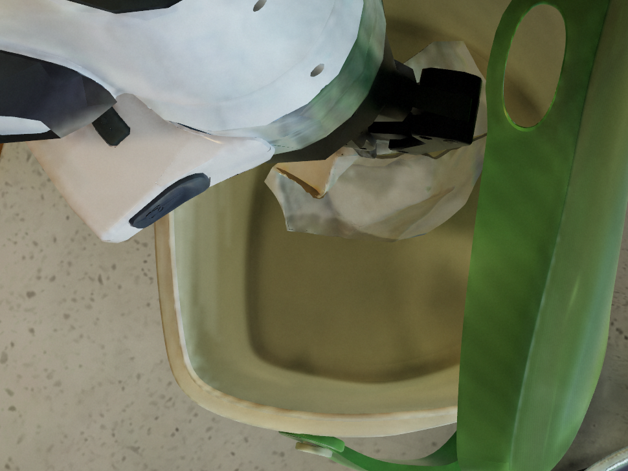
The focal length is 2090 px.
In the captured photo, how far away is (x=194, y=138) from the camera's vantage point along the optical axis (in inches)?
27.12

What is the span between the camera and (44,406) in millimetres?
1121

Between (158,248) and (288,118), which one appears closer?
(288,118)

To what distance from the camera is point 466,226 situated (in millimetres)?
1121

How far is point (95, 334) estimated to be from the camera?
44.28 inches

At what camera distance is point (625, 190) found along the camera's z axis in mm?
814

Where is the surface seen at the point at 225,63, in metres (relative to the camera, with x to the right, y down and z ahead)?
(-0.025, -0.049, 0.596)

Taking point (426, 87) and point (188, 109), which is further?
point (426, 87)

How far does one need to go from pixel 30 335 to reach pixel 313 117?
47.3cm

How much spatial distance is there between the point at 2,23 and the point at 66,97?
0.129ft

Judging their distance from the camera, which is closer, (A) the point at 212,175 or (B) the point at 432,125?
(A) the point at 212,175

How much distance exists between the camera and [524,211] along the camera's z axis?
69.2 centimetres

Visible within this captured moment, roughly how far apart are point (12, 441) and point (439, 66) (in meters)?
0.339

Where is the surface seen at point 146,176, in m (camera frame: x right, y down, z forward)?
(-0.056, -0.020, 0.696)

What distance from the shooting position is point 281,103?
2.178 feet

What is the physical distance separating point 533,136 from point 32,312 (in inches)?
19.53

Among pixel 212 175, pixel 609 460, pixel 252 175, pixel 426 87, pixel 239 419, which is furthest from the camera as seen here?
pixel 252 175

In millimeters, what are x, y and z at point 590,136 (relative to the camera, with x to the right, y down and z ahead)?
(94, -34, 713)

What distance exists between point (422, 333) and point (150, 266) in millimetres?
151

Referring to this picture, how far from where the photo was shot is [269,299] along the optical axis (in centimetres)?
112.0

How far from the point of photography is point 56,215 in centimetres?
113.3

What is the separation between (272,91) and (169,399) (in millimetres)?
487

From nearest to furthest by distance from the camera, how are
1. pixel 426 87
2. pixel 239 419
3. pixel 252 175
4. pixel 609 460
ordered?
pixel 426 87 < pixel 239 419 < pixel 609 460 < pixel 252 175
